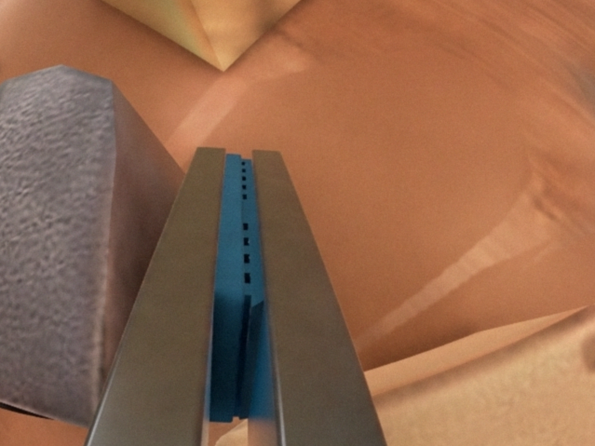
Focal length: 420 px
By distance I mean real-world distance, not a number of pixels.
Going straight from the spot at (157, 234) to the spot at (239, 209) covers 6 cm.
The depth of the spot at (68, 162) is 9 cm.
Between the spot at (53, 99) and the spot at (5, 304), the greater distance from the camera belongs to the spot at (53, 99).
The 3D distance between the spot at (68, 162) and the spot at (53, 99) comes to 3 cm.
